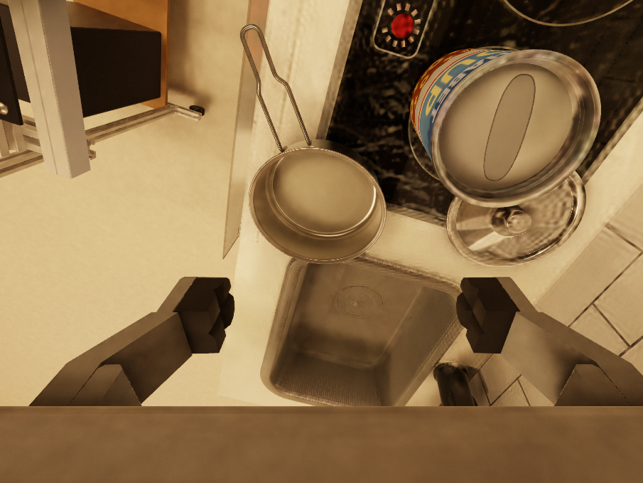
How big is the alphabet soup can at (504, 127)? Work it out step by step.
True span ~ 6.6 cm
Edges: (503, 206), (506, 50)
Apparent span = sqrt((506 - 503)**2 + (206 - 50)**2) = 156 px
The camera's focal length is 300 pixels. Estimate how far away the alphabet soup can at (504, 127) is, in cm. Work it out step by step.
Distance from the camera = focal length * true span / apparent span = 300 * 6.6 / 156 = 12.7 cm
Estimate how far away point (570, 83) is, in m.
0.12
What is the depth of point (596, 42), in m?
0.17
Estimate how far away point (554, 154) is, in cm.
13.7
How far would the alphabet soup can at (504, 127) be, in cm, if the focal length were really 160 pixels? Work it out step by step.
Distance from the camera = focal length * true span / apparent span = 160 * 6.6 / 156 = 6.8 cm
